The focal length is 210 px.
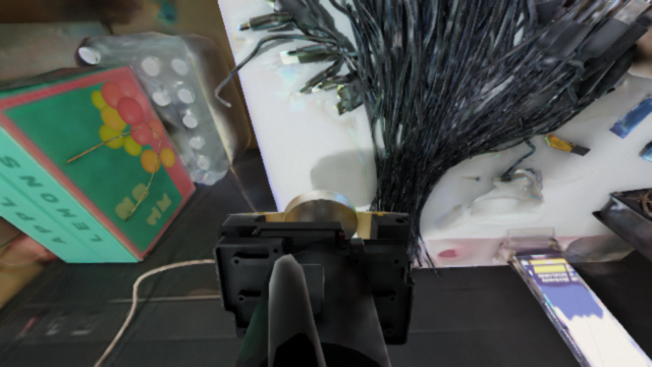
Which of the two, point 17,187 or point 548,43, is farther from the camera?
point 17,187

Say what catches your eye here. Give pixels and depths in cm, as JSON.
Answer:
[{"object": "teal cardboard box", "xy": [115, 177], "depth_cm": 39.9}, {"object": "crumpled whitish sheet", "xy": [510, 203], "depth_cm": 25.1}, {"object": "phone", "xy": [574, 307], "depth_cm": 27.3}]

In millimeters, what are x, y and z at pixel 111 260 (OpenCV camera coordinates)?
(-441, 158, 437)

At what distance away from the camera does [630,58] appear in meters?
0.173

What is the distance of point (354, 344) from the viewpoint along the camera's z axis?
0.209ft

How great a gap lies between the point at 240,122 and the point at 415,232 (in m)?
0.578

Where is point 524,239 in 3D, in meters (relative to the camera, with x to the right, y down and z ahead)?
(0.311, 0.087, 0.334)

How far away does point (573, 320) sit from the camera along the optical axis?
26.3cm

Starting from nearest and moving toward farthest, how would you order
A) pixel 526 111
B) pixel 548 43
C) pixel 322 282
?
pixel 322 282 → pixel 548 43 → pixel 526 111

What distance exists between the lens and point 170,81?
453mm

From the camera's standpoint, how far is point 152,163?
0.479 m

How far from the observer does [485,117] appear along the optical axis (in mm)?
200

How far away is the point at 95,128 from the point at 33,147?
8.8 cm

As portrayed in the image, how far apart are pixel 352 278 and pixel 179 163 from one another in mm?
621

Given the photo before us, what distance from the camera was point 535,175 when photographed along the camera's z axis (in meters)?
0.259

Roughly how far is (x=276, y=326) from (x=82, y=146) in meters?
0.525

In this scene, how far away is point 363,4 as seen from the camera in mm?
140

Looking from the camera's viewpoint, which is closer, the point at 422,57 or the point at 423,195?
the point at 422,57
